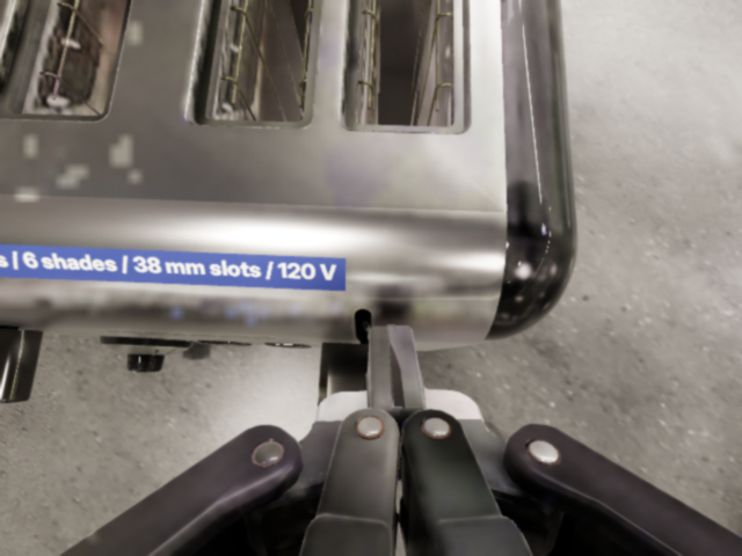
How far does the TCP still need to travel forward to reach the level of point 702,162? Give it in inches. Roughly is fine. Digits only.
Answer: 9
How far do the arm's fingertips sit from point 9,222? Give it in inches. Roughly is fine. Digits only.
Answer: 5
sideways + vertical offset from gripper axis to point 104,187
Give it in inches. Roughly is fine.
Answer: left 3, up 2
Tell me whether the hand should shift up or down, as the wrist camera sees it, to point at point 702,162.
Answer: up
